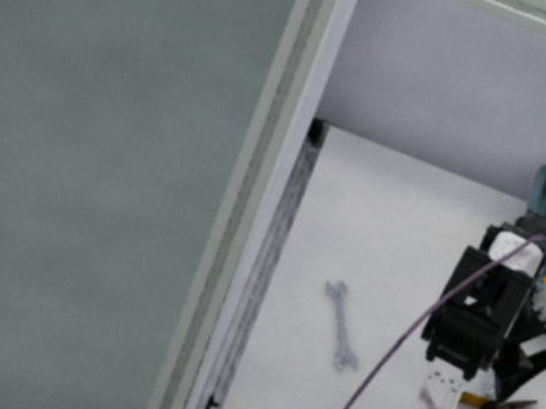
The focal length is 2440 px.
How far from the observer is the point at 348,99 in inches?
149.25

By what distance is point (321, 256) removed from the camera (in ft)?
11.665

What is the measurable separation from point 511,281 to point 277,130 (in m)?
0.500

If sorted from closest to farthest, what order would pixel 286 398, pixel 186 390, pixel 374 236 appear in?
1. pixel 186 390
2. pixel 286 398
3. pixel 374 236

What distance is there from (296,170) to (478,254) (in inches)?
33.58

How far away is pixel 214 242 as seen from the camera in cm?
264.7

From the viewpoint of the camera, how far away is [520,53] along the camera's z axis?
3664 millimetres

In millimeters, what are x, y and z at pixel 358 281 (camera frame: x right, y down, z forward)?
(123, 111, 3536)

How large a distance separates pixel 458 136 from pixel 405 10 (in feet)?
0.767

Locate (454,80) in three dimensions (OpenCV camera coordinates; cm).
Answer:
(27.7, -19.0, 372.1)

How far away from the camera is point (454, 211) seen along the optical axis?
3723 millimetres

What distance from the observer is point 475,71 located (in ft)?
12.149

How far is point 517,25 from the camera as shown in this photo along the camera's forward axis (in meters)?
3.637

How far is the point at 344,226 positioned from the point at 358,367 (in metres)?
0.296

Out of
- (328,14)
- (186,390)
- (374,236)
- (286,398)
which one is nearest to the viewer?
(328,14)

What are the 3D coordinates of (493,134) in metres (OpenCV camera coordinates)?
(0.341, -0.108, 3.763)

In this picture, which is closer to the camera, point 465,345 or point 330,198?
point 465,345

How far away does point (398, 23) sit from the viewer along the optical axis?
3.686m

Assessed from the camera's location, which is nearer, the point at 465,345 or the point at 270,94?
the point at 270,94

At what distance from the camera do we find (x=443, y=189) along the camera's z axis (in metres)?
3.757

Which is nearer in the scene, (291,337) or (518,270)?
(518,270)

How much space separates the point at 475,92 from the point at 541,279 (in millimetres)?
309

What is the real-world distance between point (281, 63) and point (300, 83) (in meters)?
0.029
